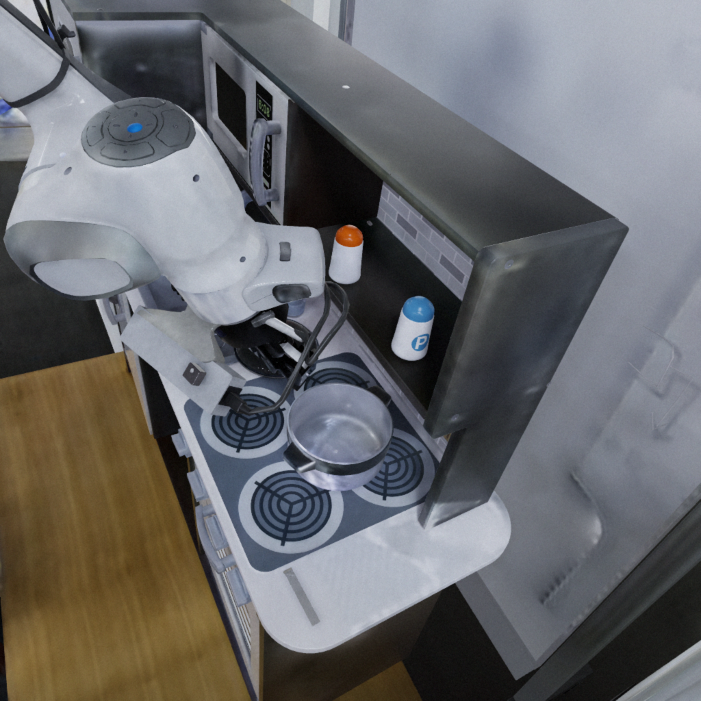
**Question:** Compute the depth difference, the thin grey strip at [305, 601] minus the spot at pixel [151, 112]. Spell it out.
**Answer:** One hundred eighty-four millimetres

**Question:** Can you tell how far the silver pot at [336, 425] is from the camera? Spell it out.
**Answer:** Seven hundred twenty-two millimetres

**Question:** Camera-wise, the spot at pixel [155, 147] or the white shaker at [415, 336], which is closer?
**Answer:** The spot at pixel [155, 147]

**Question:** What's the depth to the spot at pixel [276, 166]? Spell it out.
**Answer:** Six hundred thirty-seven millimetres

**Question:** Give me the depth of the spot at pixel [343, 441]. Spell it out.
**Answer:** Seven hundred four millimetres

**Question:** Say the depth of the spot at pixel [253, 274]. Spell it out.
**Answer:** Four hundred sixty-one millimetres

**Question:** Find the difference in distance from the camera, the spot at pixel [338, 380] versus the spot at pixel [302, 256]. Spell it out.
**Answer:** Three hundred five millimetres

